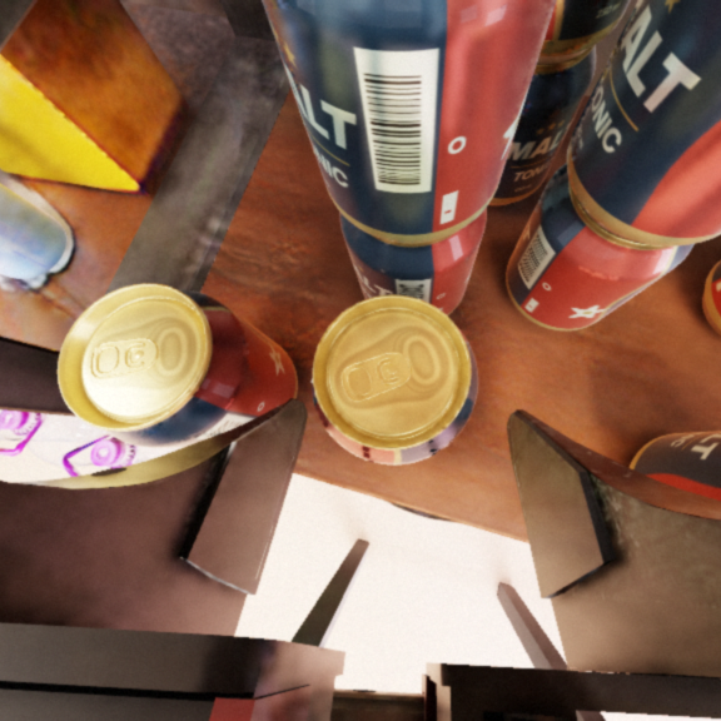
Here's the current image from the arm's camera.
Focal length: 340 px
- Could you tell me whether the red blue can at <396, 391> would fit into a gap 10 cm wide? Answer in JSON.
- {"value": true}
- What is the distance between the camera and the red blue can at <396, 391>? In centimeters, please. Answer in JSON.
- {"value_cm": 11.8}
